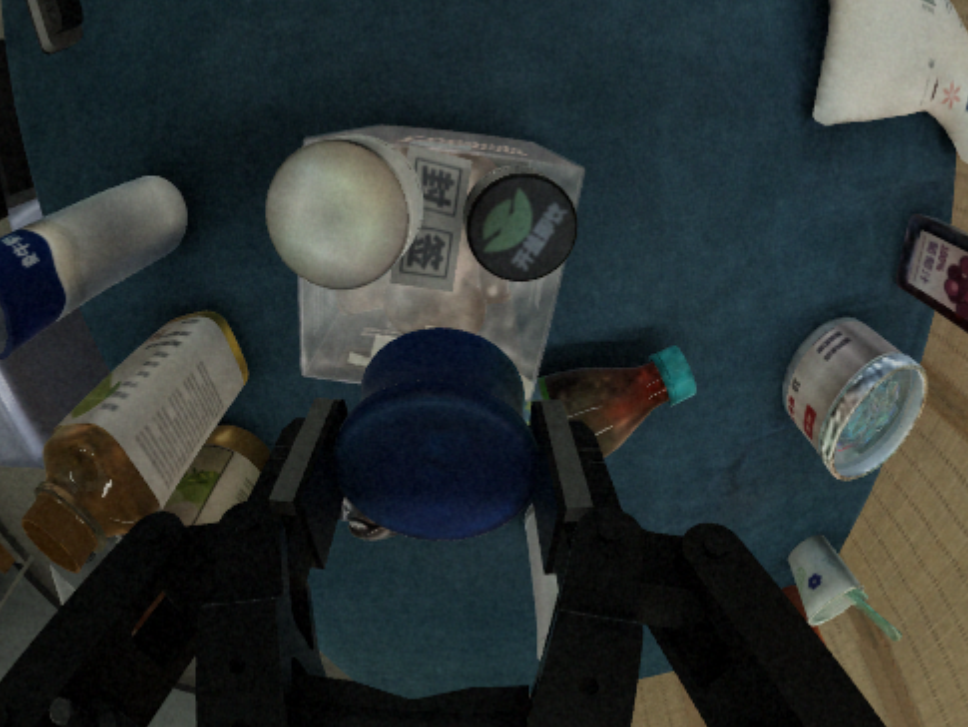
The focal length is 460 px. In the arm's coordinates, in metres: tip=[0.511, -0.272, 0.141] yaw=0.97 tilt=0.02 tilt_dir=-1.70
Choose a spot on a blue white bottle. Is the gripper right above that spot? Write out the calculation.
Blue white bottle: at (136, 228)
Going straight down, the gripper lands at: (446, 353)
Gap right in the image ≈ -0.162 m
Gap up in the image ≈ 0.035 m
Image right, in the arm's axes = (cos(yaw), sin(yaw)) = (cos(0.97), sin(0.97)) = (0.565, 0.825)
Image up, in the arm's axes = (-sin(yaw), cos(yaw)) = (-0.825, 0.565)
Move = gap right * image right + gap up * image up = -0.162 * (0.565, 0.825) + 0.035 * (-0.825, 0.565) = (-0.120, -0.114) m
Goal = tip + move = (0.511, -0.272) + (-0.120, -0.114) = (0.391, -0.386) m
Length of the move = sqrt((-0.120)^2 + (-0.114)^2) = 0.166 m
Lined up (within 0.02 m)? 0.166 >= 0.02, so no
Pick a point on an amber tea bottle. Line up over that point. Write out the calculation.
Amber tea bottle: at (140, 454)
Going straight down, the gripper lands at: (446, 353)
Gap right in the image ≈ -0.143 m
Gap up in the image ≈ -0.055 m
Image right, in the arm's axes = (cos(yaw), sin(yaw)) = (cos(0.97), sin(0.97)) = (0.565, 0.825)
Image up, in the arm's axes = (-sin(yaw), cos(yaw)) = (-0.825, 0.565)
Move = gap right * image right + gap up * image up = -0.143 * (0.565, 0.825) + (-0.055) * (-0.825, 0.565) = (-0.035, -0.149) m
Goal = tip + move = (0.511, -0.272) + (-0.035, -0.149) = (0.476, -0.421) m
Length of the move = sqrt((-0.035)^2 + (-0.149)^2) = 0.153 m
Lined up to begin with (within 0.02 m)? 0.153 >= 0.02, so no
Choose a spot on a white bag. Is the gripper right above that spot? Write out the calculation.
White bag: at (871, 48)
Going straight down, the gripper lands at: (446, 353)
Gap right in the image ≈ 0.232 m
Gap up in the image ≈ 0.148 m
Image right, in the arm's axes = (cos(yaw), sin(yaw)) = (cos(0.97), sin(0.97)) = (0.565, 0.825)
Image up, in the arm's axes = (-sin(yaw), cos(yaw)) = (-0.825, 0.565)
Move = gap right * image right + gap up * image up = 0.232 * (0.565, 0.825) + 0.148 * (-0.825, 0.565) = (0.009, 0.275) m
Goal = tip + move = (0.511, -0.272) + (0.009, 0.275) = (0.520, 0.003) m
Length of the move = sqrt(0.009^2 + 0.275^2) = 0.275 m
Lined up (within 0.02 m)? 0.275 >= 0.02, so no
